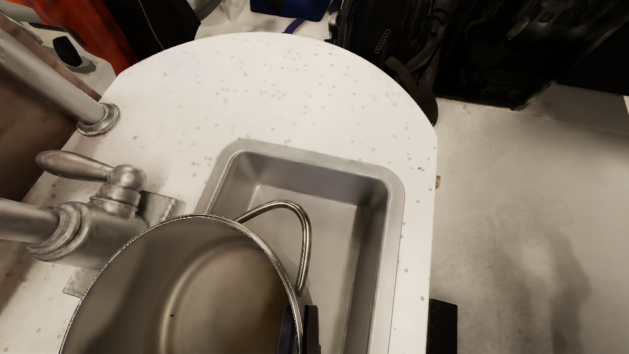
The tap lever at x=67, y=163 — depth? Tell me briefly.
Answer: 17.6 centimetres from the camera.
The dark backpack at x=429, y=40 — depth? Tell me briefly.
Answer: 70.0 centimetres from the camera.
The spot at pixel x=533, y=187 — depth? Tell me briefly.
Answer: 81.1 centimetres from the camera.
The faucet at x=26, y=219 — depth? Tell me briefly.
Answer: 12.4 centimetres from the camera.
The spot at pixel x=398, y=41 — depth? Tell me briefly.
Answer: 77.2 centimetres from the camera.
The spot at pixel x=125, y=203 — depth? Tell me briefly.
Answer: 17.5 centimetres from the camera.
